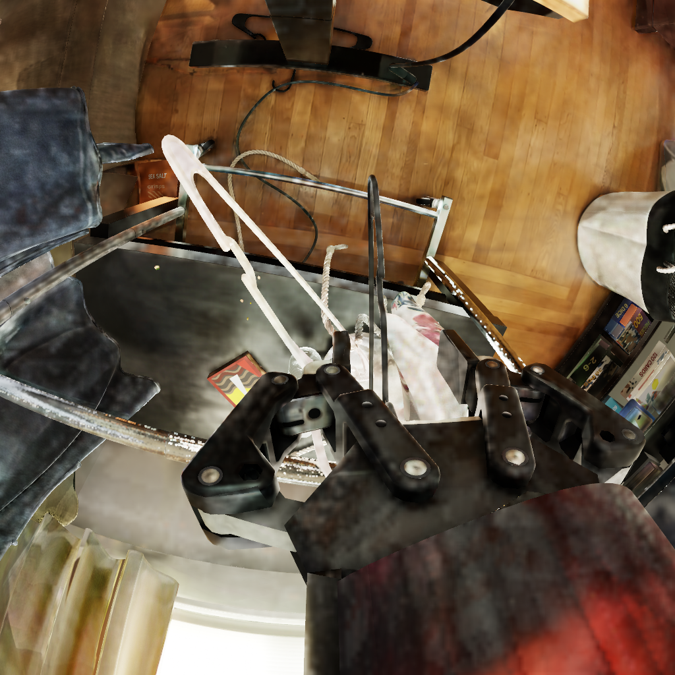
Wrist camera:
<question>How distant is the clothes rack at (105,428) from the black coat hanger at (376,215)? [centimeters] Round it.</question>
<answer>29 centimeters</answer>
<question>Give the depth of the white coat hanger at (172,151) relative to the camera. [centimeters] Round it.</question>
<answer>21 centimeters</answer>
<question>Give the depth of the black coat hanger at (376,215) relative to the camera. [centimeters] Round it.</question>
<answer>31 centimeters</answer>
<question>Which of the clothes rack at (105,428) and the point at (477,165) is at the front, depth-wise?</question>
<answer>the clothes rack at (105,428)</answer>
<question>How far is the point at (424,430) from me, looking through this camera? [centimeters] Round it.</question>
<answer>9 centimeters</answer>
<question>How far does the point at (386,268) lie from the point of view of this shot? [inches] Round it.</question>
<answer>41 inches</answer>
